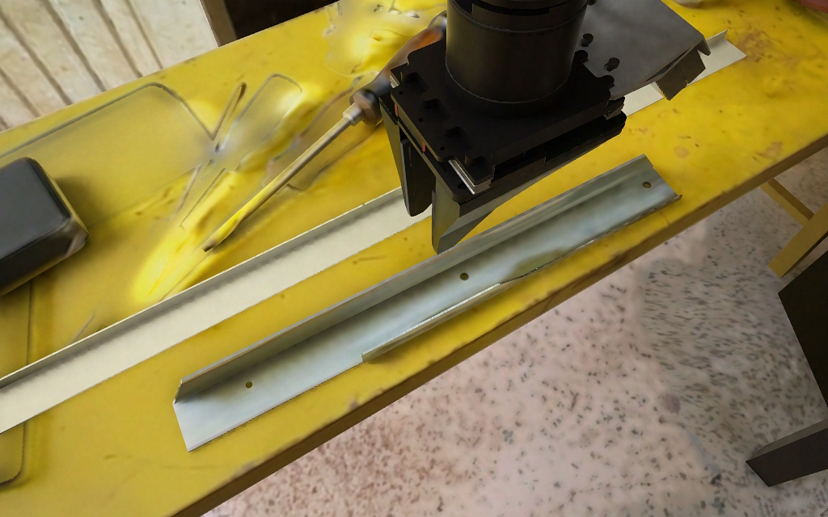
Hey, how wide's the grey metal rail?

42 mm

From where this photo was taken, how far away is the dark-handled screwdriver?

445 mm

